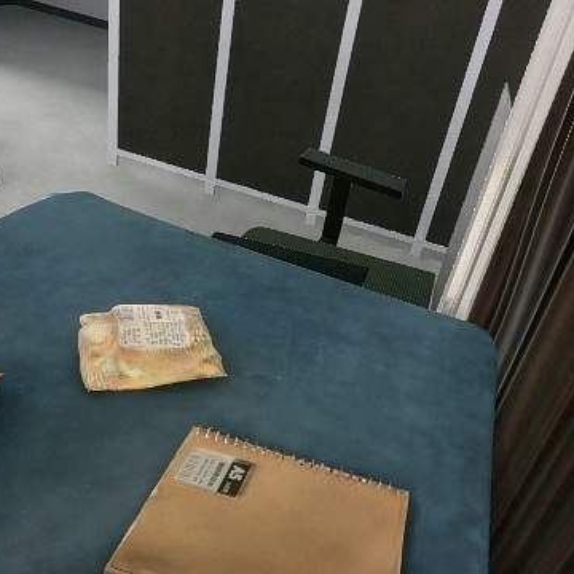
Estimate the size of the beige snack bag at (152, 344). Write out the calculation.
True size ≈ 12.9 cm
Opposite edges: (79, 350), (211, 340)
Size in pixels = √((211 − 79)² + (350 − 340)²) = 132 px
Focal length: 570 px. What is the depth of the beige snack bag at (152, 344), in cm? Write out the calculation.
Distance from the camera = focal length × true size / size in pixels = 570 × 12.9 / 132 = 55.7 cm
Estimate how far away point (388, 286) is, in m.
1.447
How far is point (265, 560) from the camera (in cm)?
42.9
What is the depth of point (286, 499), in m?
0.478
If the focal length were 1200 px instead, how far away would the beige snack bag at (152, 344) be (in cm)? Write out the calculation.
Distance from the camera = focal length × true size / size in pixels = 1200 × 12.9 / 132 = 117.3 cm
